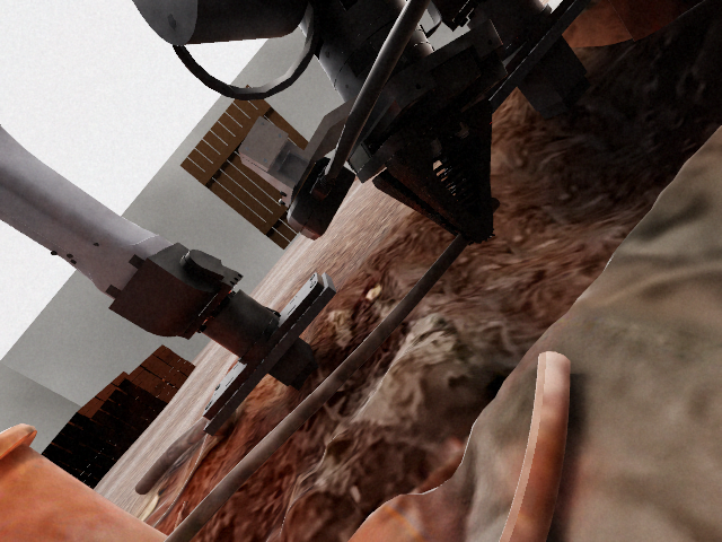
[request] need distance the curved brown rod at (538, 505) to the spot at pixel (249, 299)
(Unit: cm) Leave out the unit.
[reply] 33.3
[request] I want the one farther from the camera, the thin rod at (296, 420) or the curved brown rod at (538, 505).
[reply] thin rod
[request] Any idea how far the spot at pixel (20, 437) is from the thin rod at (296, 420)? (Unit: cm) Leave out the unit.
[reply] 25.4
[request] Order the spot at pixel (76, 189) and the spot at pixel (20, 437) by distance to the camera: which is closest?
[reply] spot at pixel (20, 437)
